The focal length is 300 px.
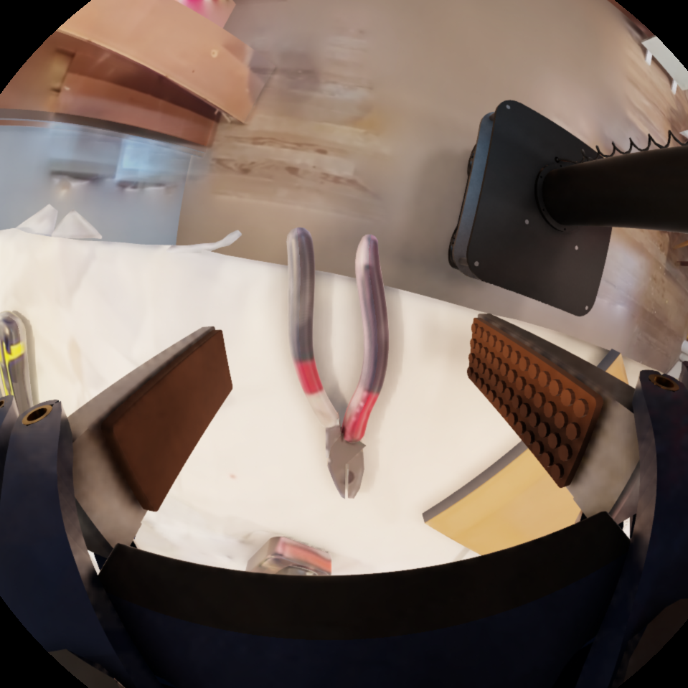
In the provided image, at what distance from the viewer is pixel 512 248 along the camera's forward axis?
2.099 feet

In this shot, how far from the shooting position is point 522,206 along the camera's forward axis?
0.60m

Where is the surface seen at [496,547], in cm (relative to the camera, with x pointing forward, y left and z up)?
(23.6, -16.0, -21.7)

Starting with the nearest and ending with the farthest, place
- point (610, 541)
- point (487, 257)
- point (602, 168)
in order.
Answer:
point (610, 541) < point (602, 168) < point (487, 257)

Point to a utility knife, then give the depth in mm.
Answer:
(17, 377), 159 mm

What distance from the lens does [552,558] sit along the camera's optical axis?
0.01 meters

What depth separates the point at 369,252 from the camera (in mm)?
145

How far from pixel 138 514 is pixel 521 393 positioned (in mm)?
84

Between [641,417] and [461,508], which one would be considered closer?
[641,417]

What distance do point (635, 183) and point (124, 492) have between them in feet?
2.22

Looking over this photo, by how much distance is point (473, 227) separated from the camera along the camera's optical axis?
629 millimetres

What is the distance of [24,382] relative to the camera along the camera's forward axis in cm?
17.0

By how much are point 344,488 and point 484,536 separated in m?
0.16

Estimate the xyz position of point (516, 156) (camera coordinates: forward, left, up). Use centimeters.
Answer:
(55.9, -43.2, 47.5)

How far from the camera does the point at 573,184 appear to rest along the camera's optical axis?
45.5 cm

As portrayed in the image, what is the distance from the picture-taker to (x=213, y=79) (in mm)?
598

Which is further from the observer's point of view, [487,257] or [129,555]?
[487,257]
